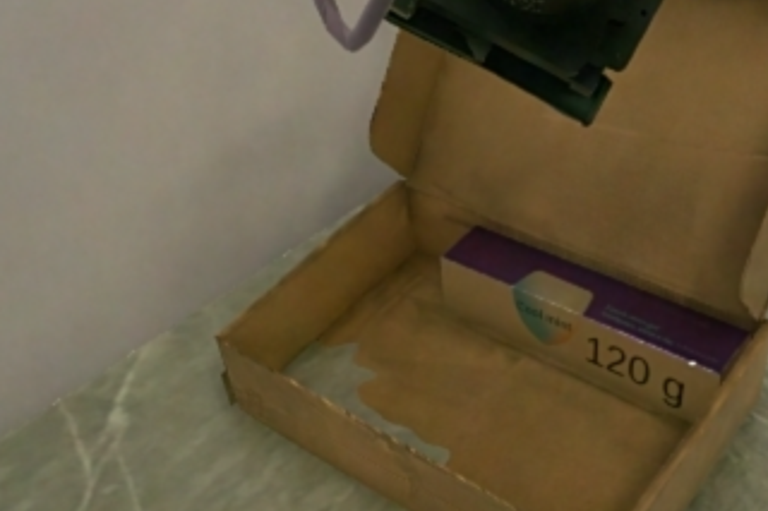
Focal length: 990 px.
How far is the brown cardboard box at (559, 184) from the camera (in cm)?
59.1
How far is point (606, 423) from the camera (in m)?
0.578
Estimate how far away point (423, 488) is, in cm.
52.1
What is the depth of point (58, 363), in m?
0.653
